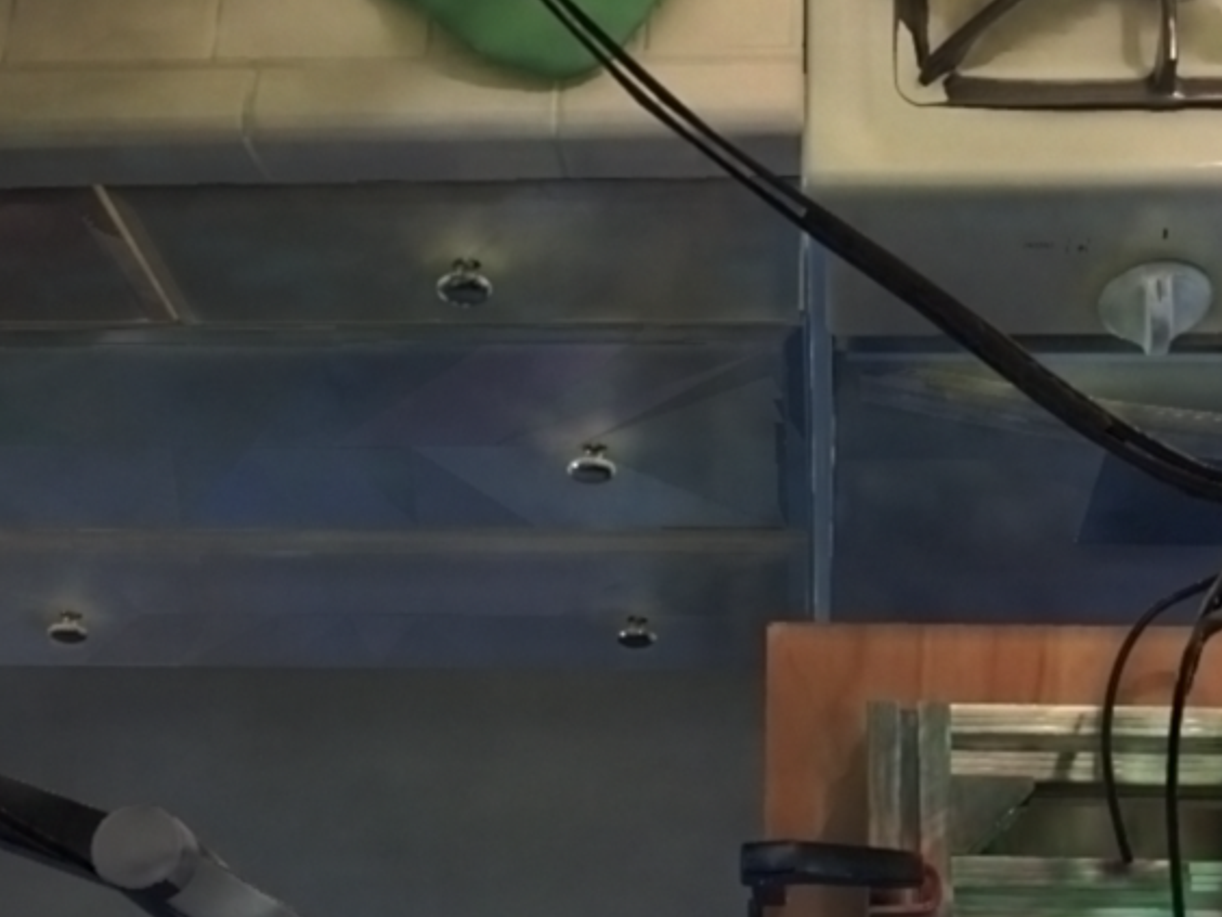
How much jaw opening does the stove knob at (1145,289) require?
5.4 cm

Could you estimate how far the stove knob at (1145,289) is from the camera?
98.7 cm

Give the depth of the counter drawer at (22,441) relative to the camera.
133.6 cm

